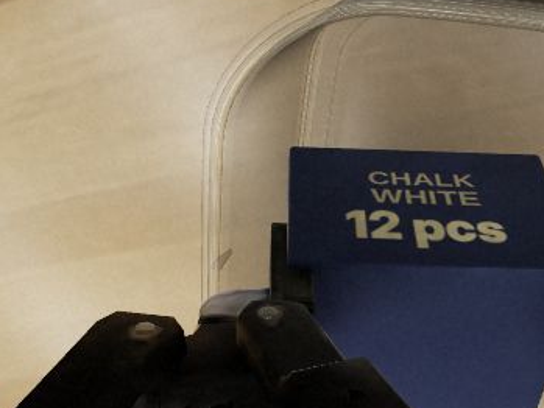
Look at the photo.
Question: In terms of distance to the camera, which is greater: point (106,341) or point (421,204)? Return JSON.
Answer: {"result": "point (421,204)"}

Question: Give me the range from the camera to point (128,35). I need it in centimeters. Return JSON.
Answer: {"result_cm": 22.8}

Question: From this vantage point, how far off is point (505,355)? I need it in centimeters. Return JSON.
Answer: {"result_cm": 15.5}

Question: I want to know how far point (187,108) is from the camera. I need it in centimeters. Return JSON.
Answer: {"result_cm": 23.9}

Question: Depth estimate for point (521,327), please. I need it in centimeters. Return JSON.
Answer: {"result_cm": 15.0}

Question: How far off is point (125,77) from whoever took this picture? I need it in centimeters. Return JSON.
Answer: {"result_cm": 23.7}

